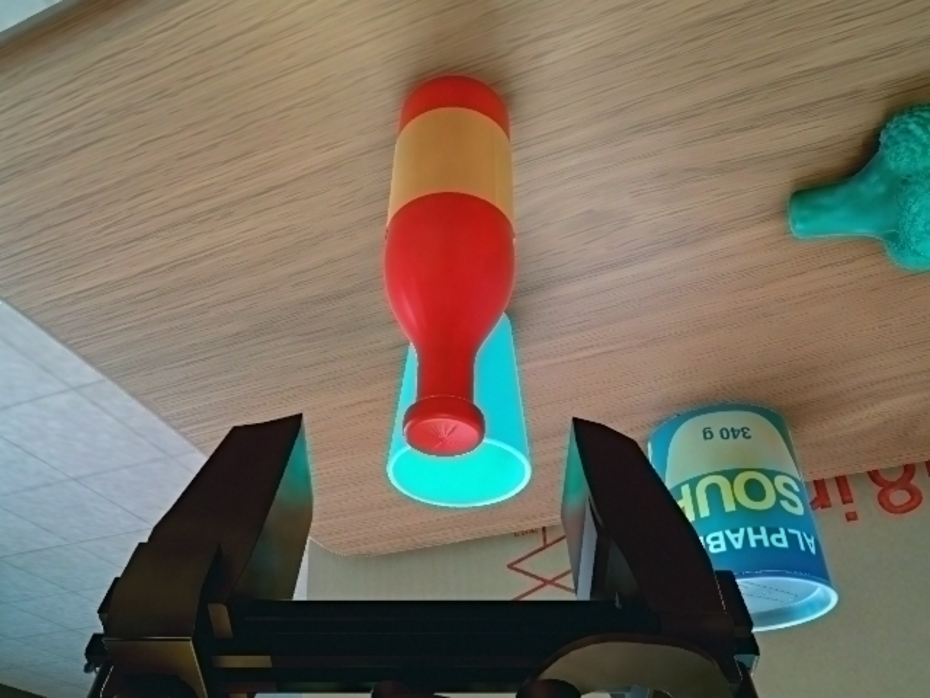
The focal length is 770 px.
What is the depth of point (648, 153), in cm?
23.2
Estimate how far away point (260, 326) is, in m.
0.300
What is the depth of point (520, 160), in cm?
23.5
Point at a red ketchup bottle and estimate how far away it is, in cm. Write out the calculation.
Position in the image: (432, 255)
Edge pixels: (383, 266), (515, 266)
Apparent size = 515 - 383 = 132 px
Physical size ~ 3.1 cm
Depth = focal length * physical size / apparent size = 770 * 3.1 / 132 = 18.1 cm
